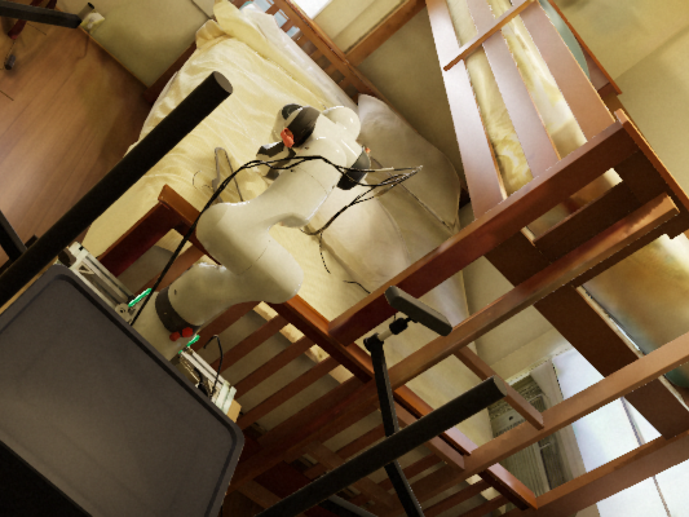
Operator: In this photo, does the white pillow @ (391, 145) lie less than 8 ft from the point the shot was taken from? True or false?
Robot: false
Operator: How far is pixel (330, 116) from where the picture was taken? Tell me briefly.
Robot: About 5.7 ft.
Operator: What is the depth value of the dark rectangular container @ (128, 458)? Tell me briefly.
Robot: Depth: 4.1 ft.
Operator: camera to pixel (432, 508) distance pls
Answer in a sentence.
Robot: The camera is 8.0 ft from pixel (432, 508).
